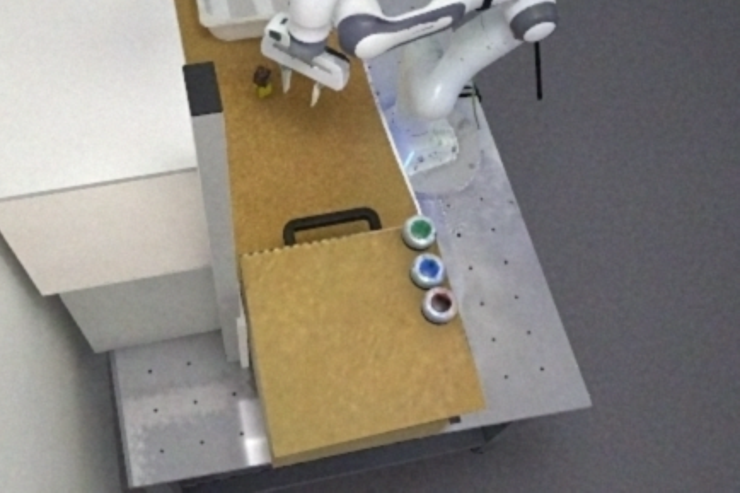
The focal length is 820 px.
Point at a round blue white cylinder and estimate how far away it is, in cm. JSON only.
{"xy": [425, 280], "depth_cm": 166.2}
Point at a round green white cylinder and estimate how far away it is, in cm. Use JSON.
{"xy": [427, 243], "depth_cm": 170.0}
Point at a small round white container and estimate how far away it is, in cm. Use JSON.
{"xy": [432, 314], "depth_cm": 163.2}
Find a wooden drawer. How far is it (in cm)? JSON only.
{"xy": [374, 220], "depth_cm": 181.9}
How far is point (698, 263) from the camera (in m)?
3.10
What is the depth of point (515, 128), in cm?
333.1
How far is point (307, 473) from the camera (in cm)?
250.1
